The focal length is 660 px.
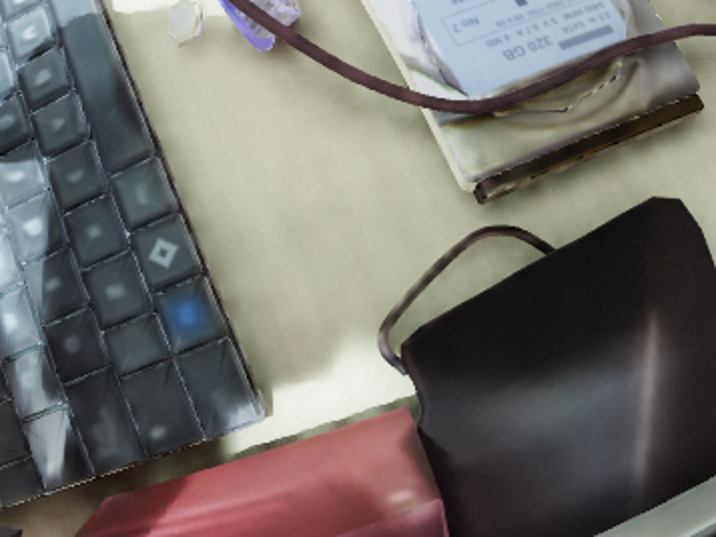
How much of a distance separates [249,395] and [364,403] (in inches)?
1.10

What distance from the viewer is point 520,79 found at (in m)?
0.159

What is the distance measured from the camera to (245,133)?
171 millimetres

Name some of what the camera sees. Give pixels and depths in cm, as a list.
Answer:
- dark brown cable (530, 91): 15.4 cm
- dark grey keyboard (113, 363): 15.6 cm

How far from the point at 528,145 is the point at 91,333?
0.120 metres

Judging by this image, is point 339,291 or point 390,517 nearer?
point 390,517

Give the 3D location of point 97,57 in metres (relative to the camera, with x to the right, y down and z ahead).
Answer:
(-0.072, -0.061, 0.170)

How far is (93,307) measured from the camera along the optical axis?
15.9 cm

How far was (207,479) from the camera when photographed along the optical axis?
14.3 cm

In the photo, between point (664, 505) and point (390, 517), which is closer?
point (664, 505)

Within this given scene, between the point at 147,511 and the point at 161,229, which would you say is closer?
the point at 147,511

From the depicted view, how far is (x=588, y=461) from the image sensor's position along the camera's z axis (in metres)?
0.138

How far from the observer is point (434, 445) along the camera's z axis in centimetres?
14.0

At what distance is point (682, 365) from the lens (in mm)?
143

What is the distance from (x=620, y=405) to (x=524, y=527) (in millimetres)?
35

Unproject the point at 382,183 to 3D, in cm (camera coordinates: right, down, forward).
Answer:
(0.6, -2.2, 16.7)

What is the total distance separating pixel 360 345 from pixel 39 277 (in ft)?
0.285

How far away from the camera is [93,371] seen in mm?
157
